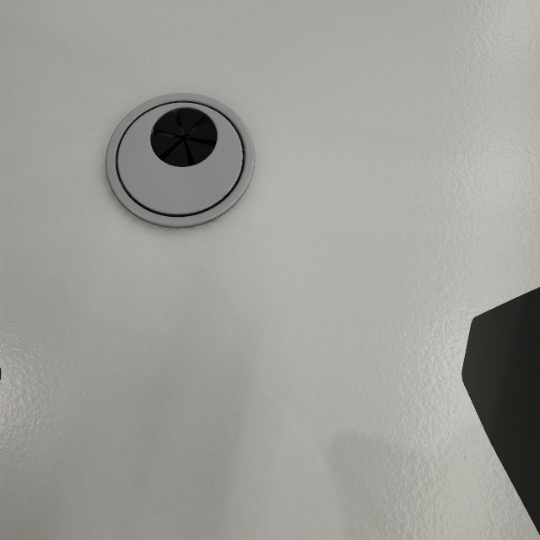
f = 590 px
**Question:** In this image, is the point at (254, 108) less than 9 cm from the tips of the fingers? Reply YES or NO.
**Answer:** NO

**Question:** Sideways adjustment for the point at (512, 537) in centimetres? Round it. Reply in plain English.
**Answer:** Something like 9 cm to the right.

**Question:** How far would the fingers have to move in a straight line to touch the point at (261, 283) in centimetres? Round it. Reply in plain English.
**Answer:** Estimated at 13 cm.

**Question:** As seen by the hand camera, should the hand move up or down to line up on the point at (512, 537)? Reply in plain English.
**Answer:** That's a move down.

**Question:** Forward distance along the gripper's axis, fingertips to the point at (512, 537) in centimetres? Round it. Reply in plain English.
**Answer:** 5 cm or so.

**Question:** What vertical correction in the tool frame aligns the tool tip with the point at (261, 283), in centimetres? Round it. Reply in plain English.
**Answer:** Move the gripper 6 cm down.

